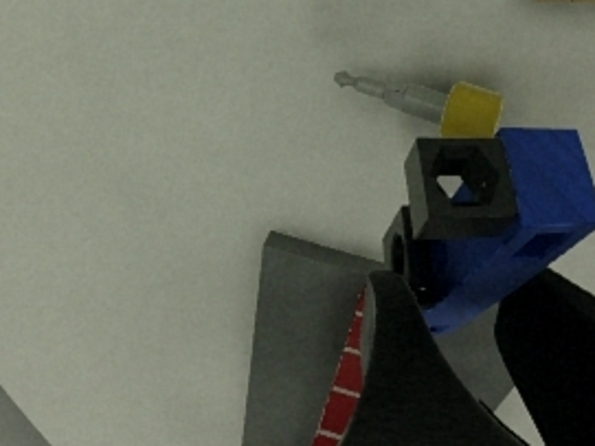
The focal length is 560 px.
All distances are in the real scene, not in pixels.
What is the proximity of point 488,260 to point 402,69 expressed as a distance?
0.081 metres

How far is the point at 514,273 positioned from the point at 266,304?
139 mm

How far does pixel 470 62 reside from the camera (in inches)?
5.87

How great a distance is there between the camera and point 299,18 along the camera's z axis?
0.156 meters

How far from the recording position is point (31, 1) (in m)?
0.177

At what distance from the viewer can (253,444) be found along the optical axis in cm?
32.7

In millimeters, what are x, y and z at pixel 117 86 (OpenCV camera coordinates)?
(-66, -49, 192)

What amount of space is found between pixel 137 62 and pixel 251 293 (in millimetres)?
112

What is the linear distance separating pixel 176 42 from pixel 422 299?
114 mm

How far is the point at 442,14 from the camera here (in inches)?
5.61

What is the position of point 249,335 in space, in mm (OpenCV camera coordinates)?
(-23, 54, 266)

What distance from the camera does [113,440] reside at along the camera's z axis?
442 mm

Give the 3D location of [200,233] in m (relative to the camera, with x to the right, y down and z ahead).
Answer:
(-0.040, 0.005, 0.229)

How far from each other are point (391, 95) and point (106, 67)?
0.340 ft

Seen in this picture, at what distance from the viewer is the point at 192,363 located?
0.993ft

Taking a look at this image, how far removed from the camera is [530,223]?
8.1 cm

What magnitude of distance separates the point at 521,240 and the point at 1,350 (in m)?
0.430

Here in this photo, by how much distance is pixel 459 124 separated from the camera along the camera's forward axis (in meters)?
0.143
